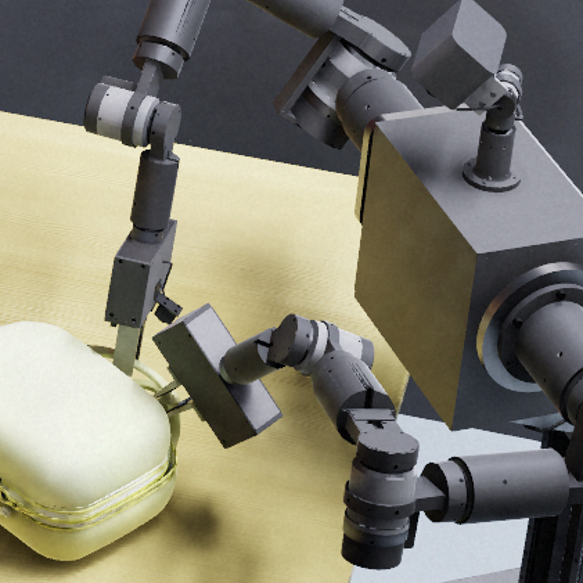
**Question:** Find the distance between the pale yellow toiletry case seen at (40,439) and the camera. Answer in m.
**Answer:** 4.04 m.

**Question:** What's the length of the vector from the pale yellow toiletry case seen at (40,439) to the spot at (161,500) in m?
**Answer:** 0.18 m.

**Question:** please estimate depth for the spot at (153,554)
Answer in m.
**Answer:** 4.13 m.

